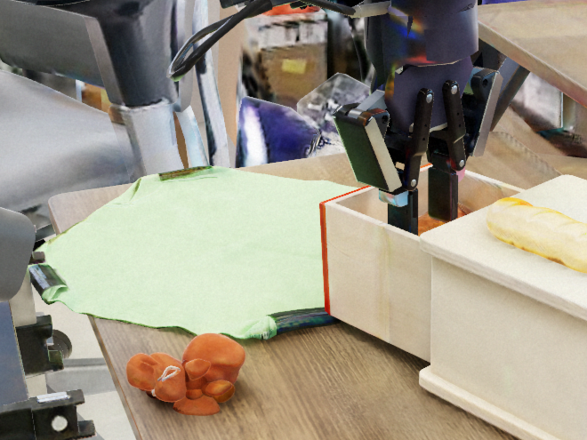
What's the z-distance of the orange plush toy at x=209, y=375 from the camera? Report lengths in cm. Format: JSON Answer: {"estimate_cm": 94.8}
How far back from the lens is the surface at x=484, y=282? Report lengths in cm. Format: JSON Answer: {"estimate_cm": 89.3}
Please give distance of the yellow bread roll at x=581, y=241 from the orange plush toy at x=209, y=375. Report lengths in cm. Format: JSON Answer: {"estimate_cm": 25.8}
